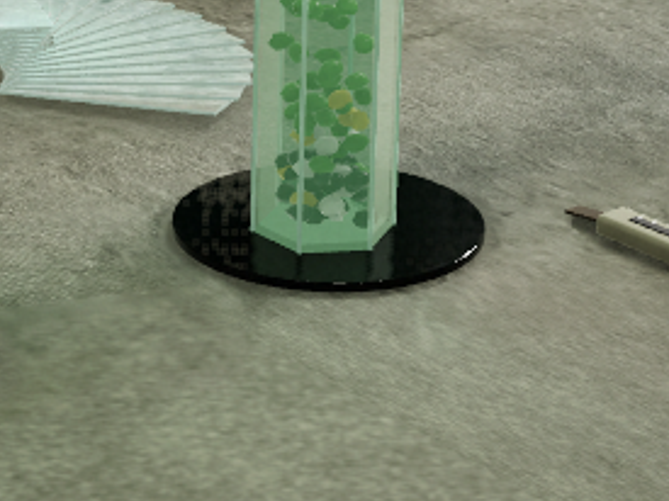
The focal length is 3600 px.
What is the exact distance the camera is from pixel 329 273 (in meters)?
1.961

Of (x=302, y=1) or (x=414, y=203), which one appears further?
(x=414, y=203)

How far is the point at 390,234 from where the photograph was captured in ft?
6.606

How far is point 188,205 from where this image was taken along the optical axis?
204.4 cm

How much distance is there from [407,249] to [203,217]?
4.74 inches

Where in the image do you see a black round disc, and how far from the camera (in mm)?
(409,259), 1983 mm

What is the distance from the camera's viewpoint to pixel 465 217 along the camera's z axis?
203.9 centimetres

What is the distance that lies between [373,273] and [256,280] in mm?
64

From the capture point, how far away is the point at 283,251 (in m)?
1.987

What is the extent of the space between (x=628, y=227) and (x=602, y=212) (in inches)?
1.44

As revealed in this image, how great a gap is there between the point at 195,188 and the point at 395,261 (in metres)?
0.150

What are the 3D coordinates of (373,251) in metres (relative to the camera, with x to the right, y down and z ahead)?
(0.022, 0.001, 1.991)

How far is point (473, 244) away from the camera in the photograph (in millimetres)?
2004

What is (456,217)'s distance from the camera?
2039 millimetres

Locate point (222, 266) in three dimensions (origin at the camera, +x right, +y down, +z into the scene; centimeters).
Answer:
(-6.1, 0.9, 196.9)

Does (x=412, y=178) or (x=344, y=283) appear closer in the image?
(x=344, y=283)

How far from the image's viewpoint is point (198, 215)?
2031mm
